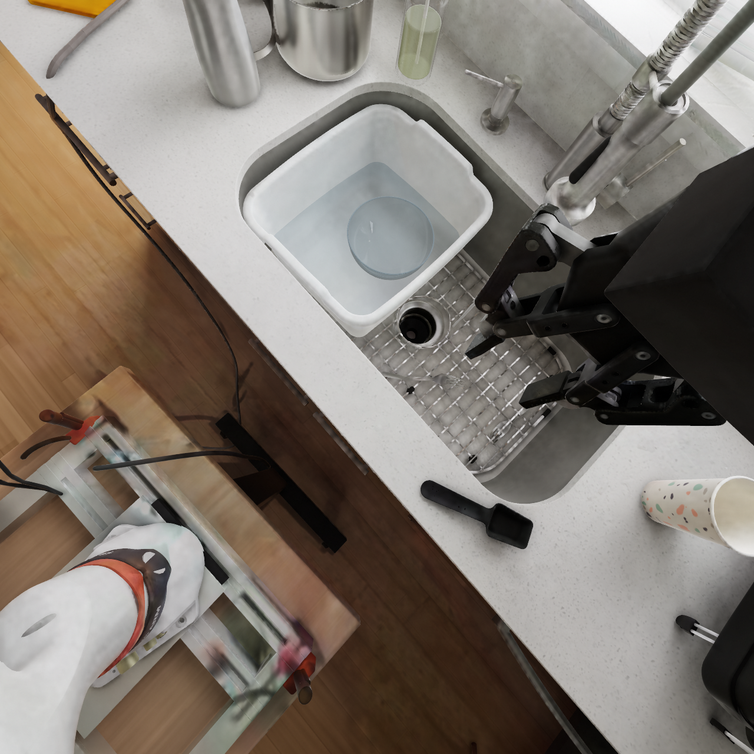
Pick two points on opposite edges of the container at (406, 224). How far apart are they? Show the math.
Real size ≈ 32.4 cm
Opposite edges: (311, 142), (432, 276)
Size in pixels = √((432 − 311)² + (276 − 142)²) = 181 px
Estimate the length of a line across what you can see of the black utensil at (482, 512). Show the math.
Real size ≈ 15.0 cm
Opposite edges: (426, 480), (529, 539)
Size in pixels = √((529 − 426)² + (539 − 480)²) = 119 px
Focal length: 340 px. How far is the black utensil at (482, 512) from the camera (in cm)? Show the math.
Depth = focal length × real size ÷ size in pixels = 340 × 15.0 ÷ 119 = 42.9 cm
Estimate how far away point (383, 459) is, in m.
0.473
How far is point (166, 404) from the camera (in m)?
1.321
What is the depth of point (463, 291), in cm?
80.4
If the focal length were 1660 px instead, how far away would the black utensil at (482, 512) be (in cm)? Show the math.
Depth = focal length × real size ÷ size in pixels = 1660 × 15.0 ÷ 119 = 209.2 cm
